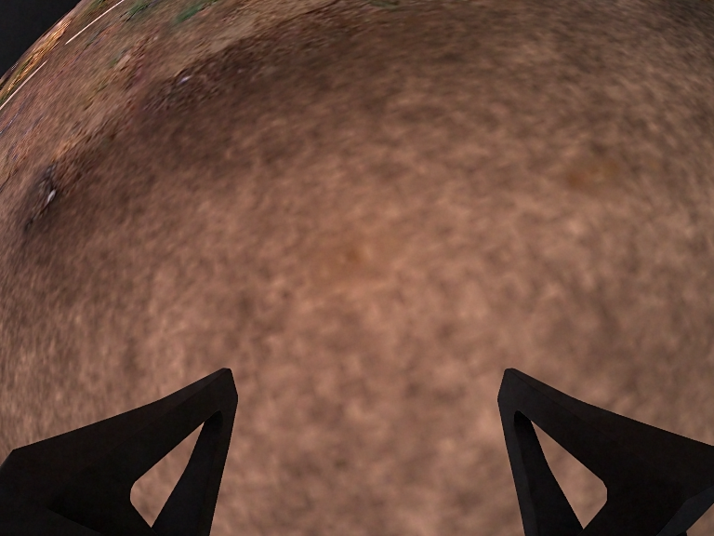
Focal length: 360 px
measured depth of point (193, 424) ... 8.1 cm
point (37, 495) depth from viewpoint ... 3.2 cm
point (200, 501) observed depth ... 7.9 cm
distance from point (559, 521) to point (130, 436) ... 10.9 cm
d(point (200, 501), point (149, 420)) ... 3.5 cm
point (559, 521) farther than point (74, 494) by ... 3.4 cm
